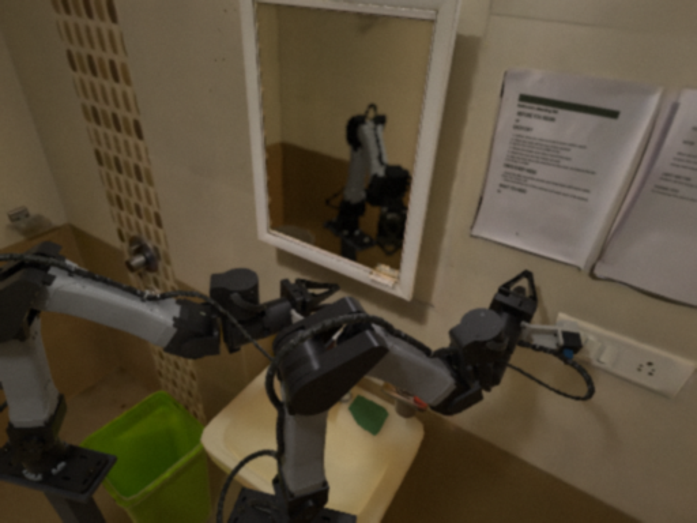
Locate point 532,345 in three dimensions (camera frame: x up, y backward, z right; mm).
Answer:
(-131, -676, 288)

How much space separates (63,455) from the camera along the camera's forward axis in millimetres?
781

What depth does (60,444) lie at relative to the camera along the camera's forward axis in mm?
773

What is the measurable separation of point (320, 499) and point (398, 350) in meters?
0.29

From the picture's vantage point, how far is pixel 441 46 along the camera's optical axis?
591 mm

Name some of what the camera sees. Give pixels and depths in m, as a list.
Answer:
- chrome wall tap [150,264]: 1.555 m
- white mirrored cabinet door [351,164]: 0.769 m
- white wall switch plate [659,372]: 0.741 m
- printed paper sheet [561,179]: 0.689 m
- green cloth [377,413]: 1.157 m

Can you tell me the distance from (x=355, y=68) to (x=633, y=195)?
1.519ft

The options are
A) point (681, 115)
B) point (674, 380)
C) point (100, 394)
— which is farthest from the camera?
point (100, 394)

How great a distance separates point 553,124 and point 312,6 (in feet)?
1.35

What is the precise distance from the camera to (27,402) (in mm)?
669

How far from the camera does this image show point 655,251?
0.66 m

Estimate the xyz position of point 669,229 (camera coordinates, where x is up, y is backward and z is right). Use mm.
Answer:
(47, -638, 472)

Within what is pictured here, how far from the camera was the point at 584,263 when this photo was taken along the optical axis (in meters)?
0.73

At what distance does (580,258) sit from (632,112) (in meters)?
0.24

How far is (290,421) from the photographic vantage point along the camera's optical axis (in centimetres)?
53.5

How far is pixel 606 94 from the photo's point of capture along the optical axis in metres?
0.61

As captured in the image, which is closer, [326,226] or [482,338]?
[482,338]

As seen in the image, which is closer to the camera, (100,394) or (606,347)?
(606,347)
